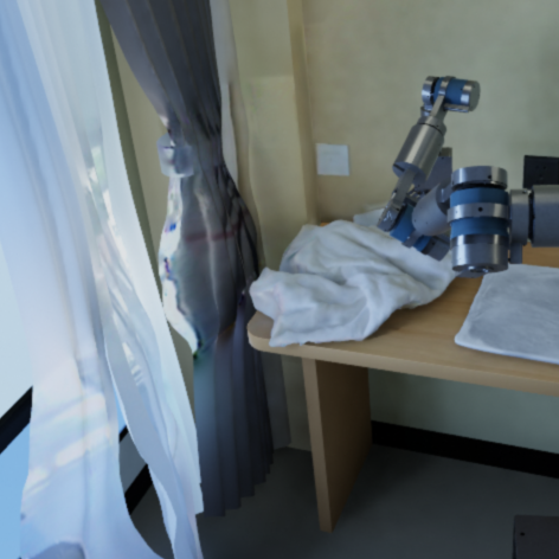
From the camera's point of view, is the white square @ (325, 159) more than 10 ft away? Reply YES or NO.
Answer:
NO
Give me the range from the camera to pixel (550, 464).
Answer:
8.5 ft
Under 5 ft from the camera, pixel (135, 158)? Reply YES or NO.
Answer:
NO
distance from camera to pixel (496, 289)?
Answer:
6.8 ft
